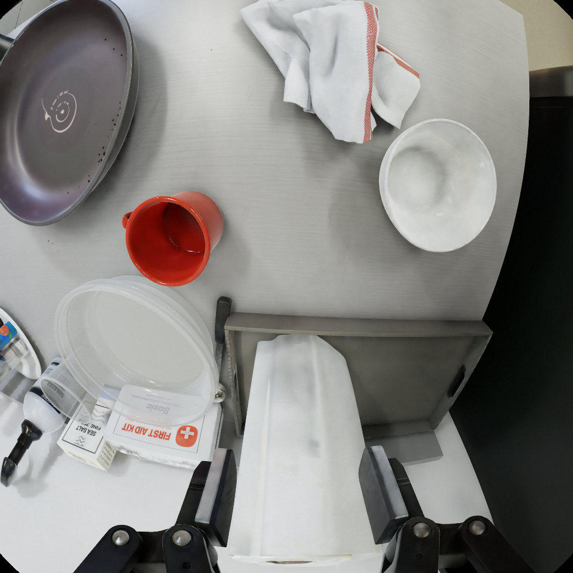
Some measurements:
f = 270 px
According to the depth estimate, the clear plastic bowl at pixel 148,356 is 37.9 cm from the camera.
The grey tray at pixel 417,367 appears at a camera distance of 40.5 cm.
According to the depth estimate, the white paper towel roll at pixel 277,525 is 14.9 cm from the camera.
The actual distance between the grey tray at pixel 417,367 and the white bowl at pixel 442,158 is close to 32.6 cm.
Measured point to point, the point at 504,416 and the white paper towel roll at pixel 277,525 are 43.7 cm apart.
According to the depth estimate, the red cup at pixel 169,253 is 29.8 cm from the camera.
